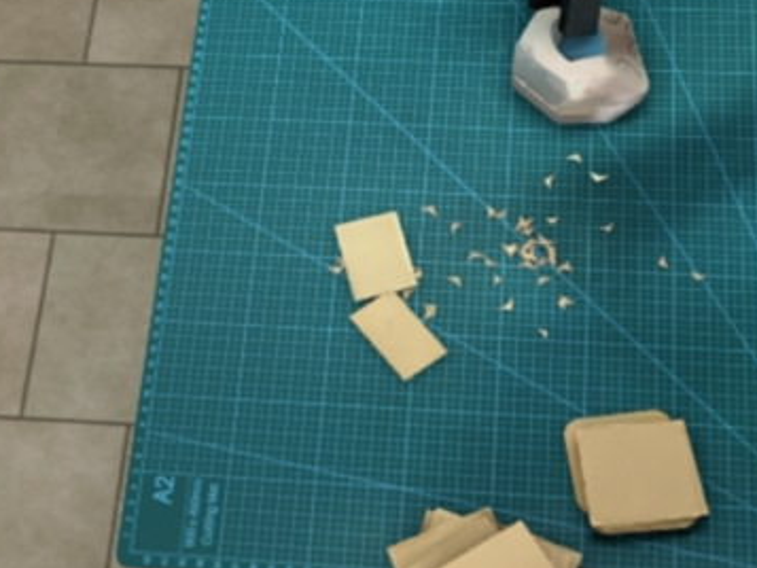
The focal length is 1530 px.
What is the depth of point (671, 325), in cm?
89.9
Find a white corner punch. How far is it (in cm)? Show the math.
Pixel: (556, 87)
Edge pixels: (513, 64), (641, 64)
Span in the image = 641 − 513 = 128 px
Real span ≈ 8.0 cm
Depth = focal length × real span ÷ span in the image = 1530 × 8.0 ÷ 128 = 95.6 cm
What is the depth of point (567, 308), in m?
0.908
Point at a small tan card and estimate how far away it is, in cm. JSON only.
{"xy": [414, 344], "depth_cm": 90.3}
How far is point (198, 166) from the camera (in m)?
0.967
